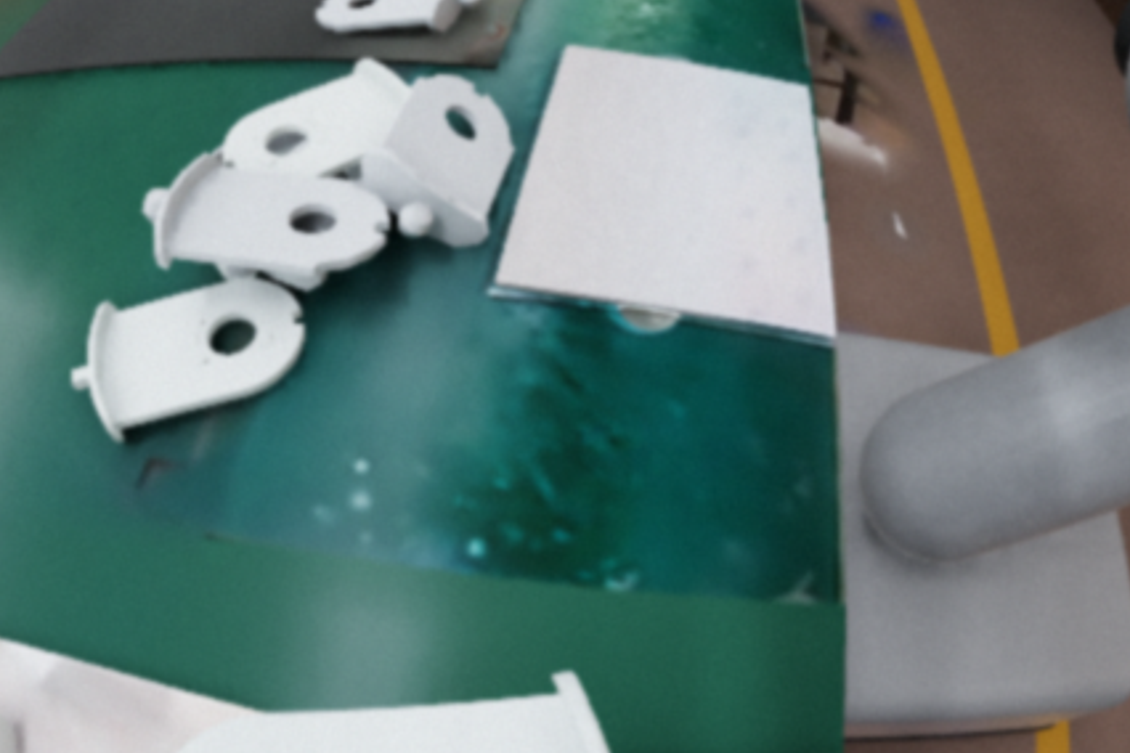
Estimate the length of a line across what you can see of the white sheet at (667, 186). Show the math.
Actual span ≈ 13.5 cm
Endpoints: (529, 164), (824, 212)
Apparent span = √((824 − 529)² + (212 − 164)²) = 299 px
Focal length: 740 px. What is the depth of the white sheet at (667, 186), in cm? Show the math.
Depth = focal length × actual span ÷ apparent span = 740 × 13.5 ÷ 299 = 33.4 cm
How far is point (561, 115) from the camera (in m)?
0.333
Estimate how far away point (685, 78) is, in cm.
36.1
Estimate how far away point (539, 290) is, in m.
0.282
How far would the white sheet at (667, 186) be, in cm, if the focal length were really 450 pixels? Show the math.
Depth = focal length × actual span ÷ apparent span = 450 × 13.5 ÷ 299 = 20.3 cm
